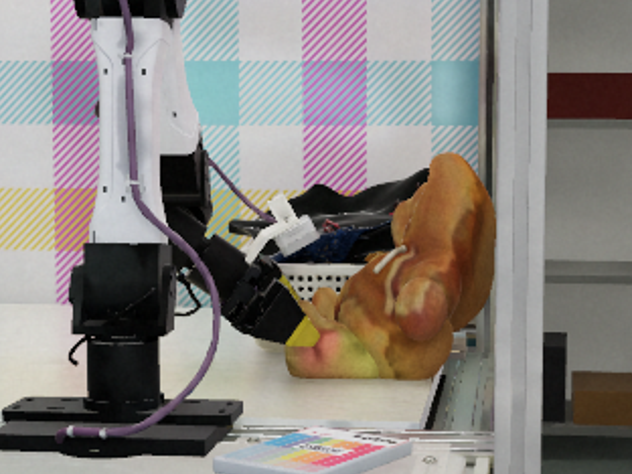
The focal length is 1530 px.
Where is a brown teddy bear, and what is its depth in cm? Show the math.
Position in the image: (452, 213)
Endpoints: (328, 378), (492, 204)
Size in pixels = sqrt((492 - 328)**2 + (378 - 204)**2) = 239 px
True size ~ 24.8 cm
Distance = focal length * true size / size in pixels = 1530 * 24.8 / 239 = 158.8 cm
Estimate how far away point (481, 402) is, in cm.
176.8
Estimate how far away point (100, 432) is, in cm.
122.2
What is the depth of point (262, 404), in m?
1.46
